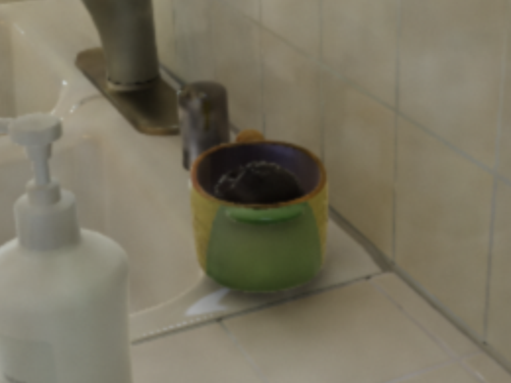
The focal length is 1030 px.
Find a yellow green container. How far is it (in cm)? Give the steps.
Pixel: (238, 246)
Edges: (190, 211), (327, 211)
Span in pixels = 327 - 190 = 137 px
True span ≈ 9.2 cm
Depth = focal length * true span / span in pixels = 1030 * 9.2 / 137 = 69.2 cm
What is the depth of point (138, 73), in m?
1.013
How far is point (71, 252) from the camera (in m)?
0.463
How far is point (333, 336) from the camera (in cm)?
64.6
